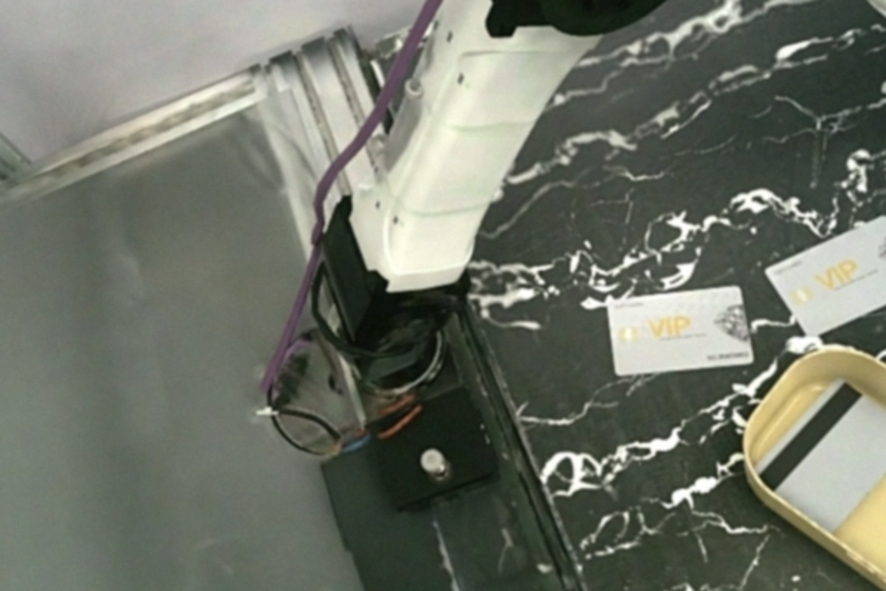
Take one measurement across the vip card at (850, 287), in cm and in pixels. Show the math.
Actual size ≈ 5.5 cm
Edges: (828, 239), (863, 314)
Size in pixels = sqrt((863 - 828)^2 + (314 - 239)^2) = 83 px
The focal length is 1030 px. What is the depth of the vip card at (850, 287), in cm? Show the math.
Depth = focal length * actual size / size in pixels = 1030 * 5.5 / 83 = 68.3 cm
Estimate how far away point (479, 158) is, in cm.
49.0
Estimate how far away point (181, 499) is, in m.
0.72
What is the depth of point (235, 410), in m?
0.74
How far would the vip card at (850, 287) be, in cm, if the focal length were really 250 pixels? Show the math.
Depth = focal length * actual size / size in pixels = 250 * 5.5 / 83 = 16.6 cm
